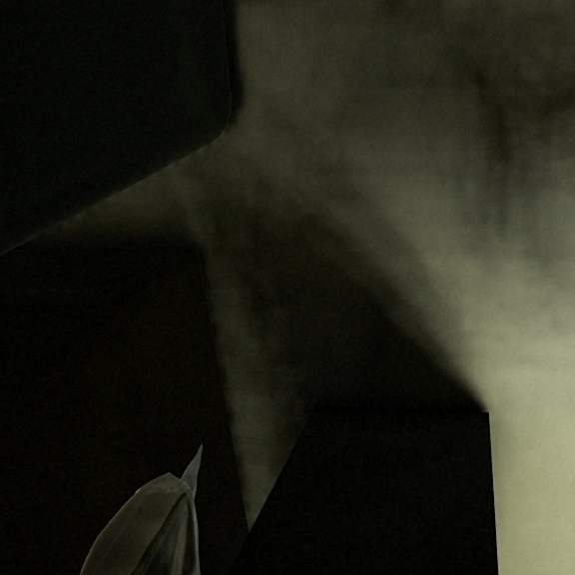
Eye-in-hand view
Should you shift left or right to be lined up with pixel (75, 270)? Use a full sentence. The side of the gripper that pixel (75, 270) is on is the left.
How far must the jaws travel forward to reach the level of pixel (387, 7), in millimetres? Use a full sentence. The gripper's remaining advance to be level with pixel (387, 7) is 39 mm.
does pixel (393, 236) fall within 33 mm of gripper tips No
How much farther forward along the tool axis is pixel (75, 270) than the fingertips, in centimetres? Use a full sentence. To be level with pixel (75, 270), the gripper must still advance 3.6 cm.
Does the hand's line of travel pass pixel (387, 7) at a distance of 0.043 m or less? No
